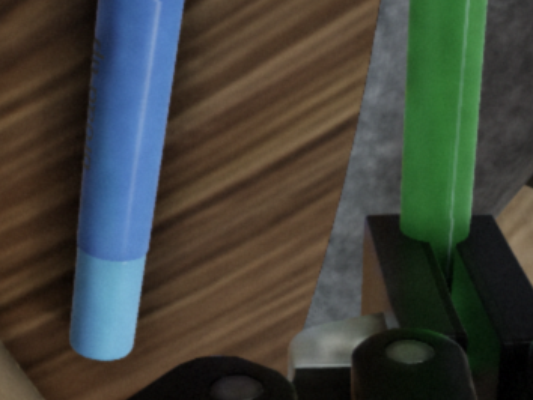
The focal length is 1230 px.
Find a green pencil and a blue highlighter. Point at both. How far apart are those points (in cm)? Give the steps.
Green pencil: pixel (449, 87), depth ≈ 14.8 cm
Blue highlighter: pixel (137, 26), depth ≈ 24.2 cm
Offset in the image plane ≈ 5.0 cm
Depth offset = 24.2 - 14.8 = 9.4 cm
Straight-line distance = √(offset in the image plane² + depth offset²) = √(5.0² + 9.4²) = 10.6 cm
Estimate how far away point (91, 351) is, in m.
0.279
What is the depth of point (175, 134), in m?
0.271
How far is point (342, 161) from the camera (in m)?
0.274
